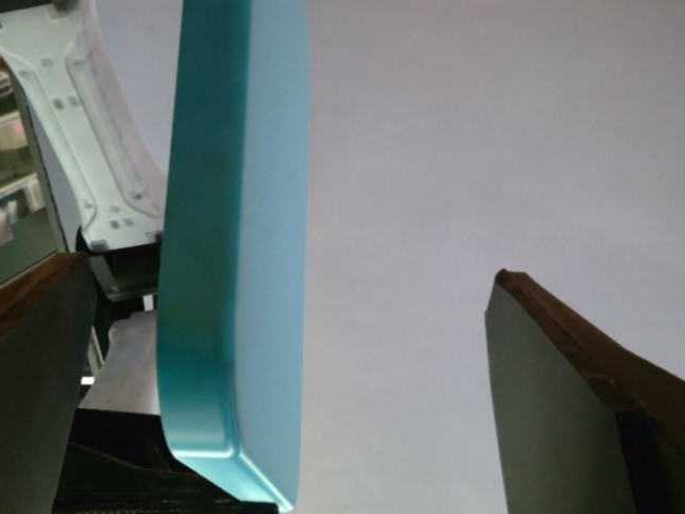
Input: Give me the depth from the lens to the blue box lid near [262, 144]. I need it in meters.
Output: The depth is 0.182 meters.
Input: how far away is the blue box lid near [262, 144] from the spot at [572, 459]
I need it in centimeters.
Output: I get 10.0 centimeters.
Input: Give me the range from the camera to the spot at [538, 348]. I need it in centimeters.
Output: The depth is 12.1 centimeters.
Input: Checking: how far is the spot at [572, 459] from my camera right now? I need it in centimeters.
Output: It's 10.7 centimeters away.
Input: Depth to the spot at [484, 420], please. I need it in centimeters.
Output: 88.7 centimeters or so.
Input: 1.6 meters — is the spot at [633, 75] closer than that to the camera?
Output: Yes.
